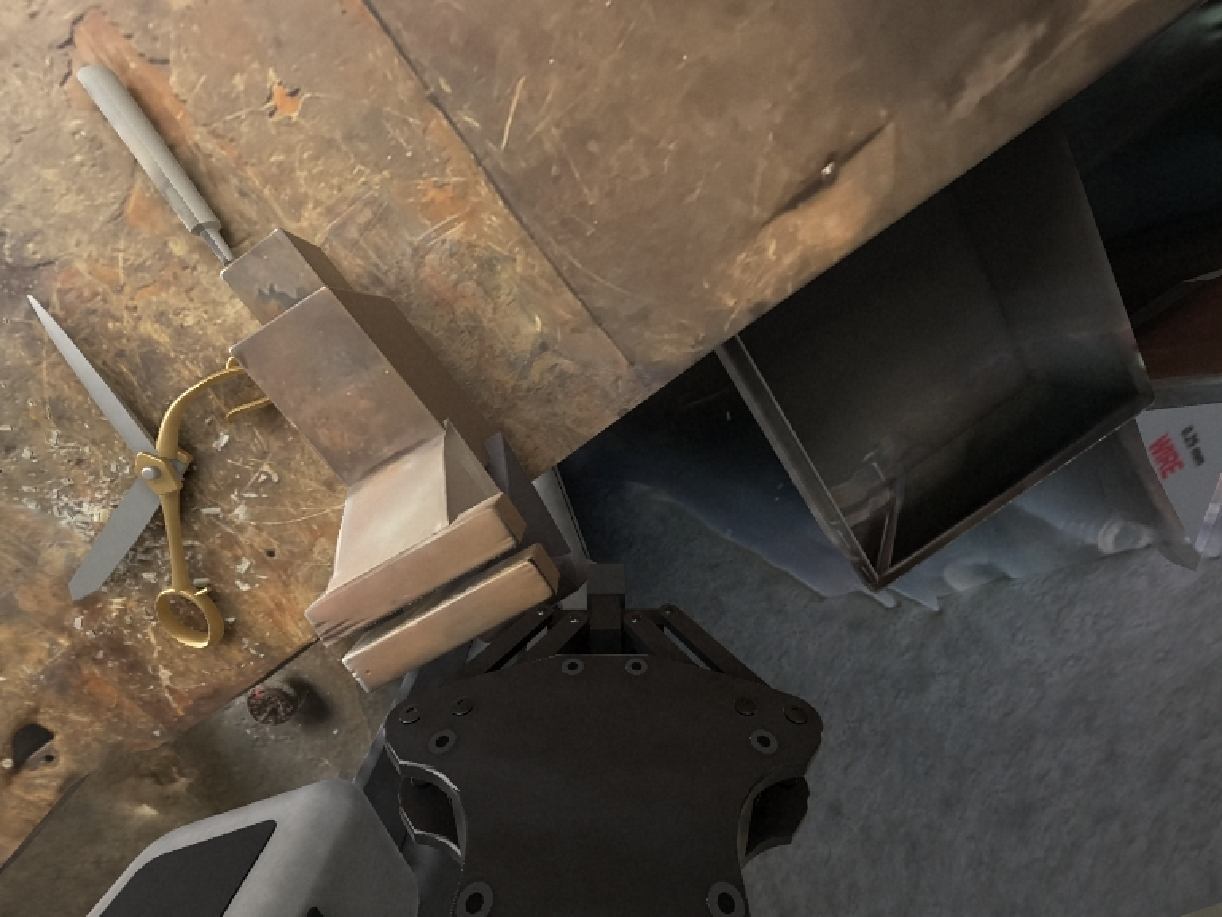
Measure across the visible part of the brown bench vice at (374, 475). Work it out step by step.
True size ~ 16.8 cm
Edges: (286, 311), (435, 589)
Size in the image = sqrt((435 - 286)**2 + (589 - 311)**2) = 315 px
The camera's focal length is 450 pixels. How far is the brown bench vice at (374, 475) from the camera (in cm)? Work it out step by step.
Depth = focal length * true size / size in the image = 450 * 16.8 / 315 = 24.0 cm
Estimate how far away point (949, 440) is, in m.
0.536
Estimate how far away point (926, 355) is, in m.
0.509
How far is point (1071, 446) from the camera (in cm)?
44.5
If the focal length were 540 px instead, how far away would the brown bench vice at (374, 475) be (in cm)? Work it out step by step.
Depth = focal length * true size / size in the image = 540 * 16.8 / 315 = 28.8 cm
